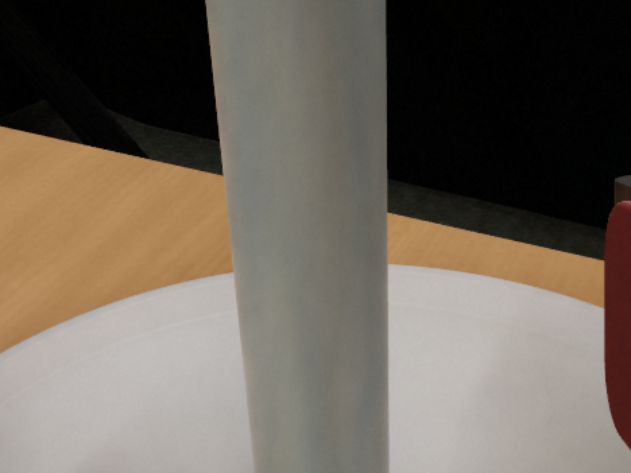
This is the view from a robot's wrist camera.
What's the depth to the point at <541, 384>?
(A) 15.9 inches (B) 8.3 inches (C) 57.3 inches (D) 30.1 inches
(B)

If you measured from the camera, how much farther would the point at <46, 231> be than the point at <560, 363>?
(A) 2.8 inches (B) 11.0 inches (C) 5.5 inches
(A)

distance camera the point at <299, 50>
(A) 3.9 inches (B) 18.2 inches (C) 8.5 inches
(A)

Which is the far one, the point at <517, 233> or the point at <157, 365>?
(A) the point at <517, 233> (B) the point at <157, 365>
(A)

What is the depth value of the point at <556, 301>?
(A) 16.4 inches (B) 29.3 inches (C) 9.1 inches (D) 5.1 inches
(C)

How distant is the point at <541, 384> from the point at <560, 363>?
0.3 inches

